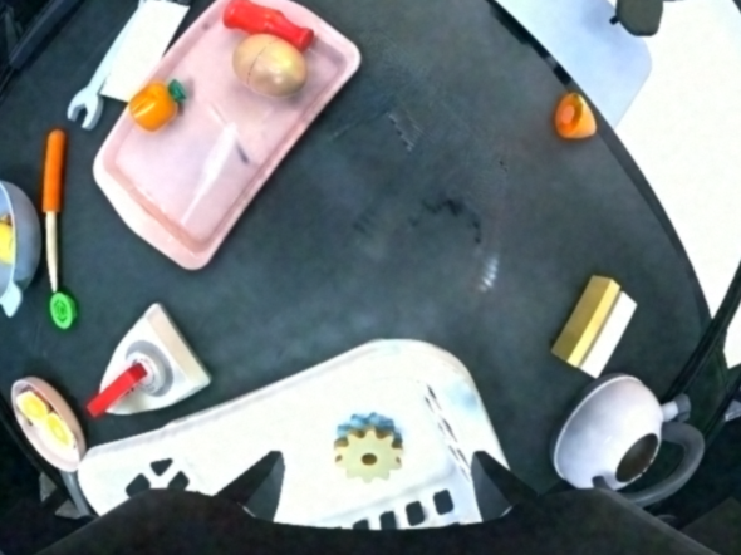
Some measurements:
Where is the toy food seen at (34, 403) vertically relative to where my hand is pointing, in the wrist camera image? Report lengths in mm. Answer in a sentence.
Go 98 millimetres down.
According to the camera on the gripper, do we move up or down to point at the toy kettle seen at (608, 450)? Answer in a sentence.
I'd say down.
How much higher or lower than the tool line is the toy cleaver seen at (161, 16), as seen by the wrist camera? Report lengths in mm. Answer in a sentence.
Move 276 millimetres up.
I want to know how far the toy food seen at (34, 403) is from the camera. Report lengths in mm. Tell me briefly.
212 millimetres, roughly.
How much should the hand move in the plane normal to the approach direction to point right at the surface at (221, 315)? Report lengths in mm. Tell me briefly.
121 millimetres left and 12 millimetres up.
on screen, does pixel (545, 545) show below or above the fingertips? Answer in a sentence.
In the image, pixel (545, 545) is below the fingertips.
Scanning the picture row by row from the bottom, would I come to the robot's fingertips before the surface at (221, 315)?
Yes.
